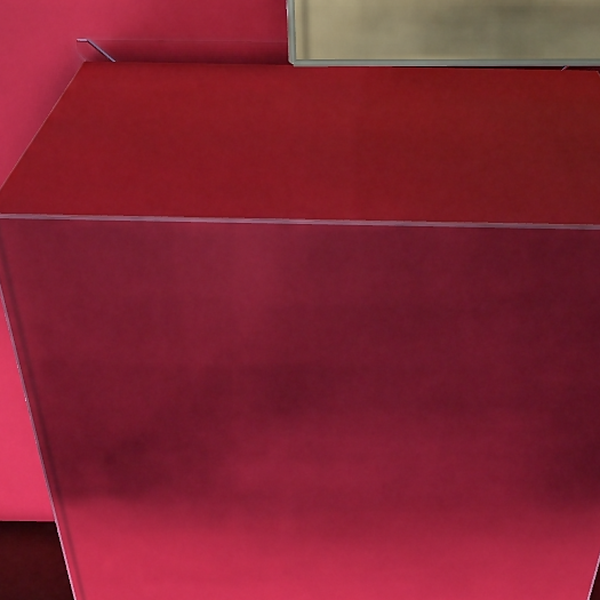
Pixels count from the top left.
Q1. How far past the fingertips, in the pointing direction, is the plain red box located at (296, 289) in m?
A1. 0.010 m

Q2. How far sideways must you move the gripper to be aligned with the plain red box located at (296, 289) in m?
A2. 0.006 m to the left

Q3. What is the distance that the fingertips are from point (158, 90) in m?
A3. 0.075 m

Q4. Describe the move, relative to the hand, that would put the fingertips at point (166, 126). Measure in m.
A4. 0.024 m to the left; 0.051 m up; 0.034 m forward

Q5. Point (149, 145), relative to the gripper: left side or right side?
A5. left

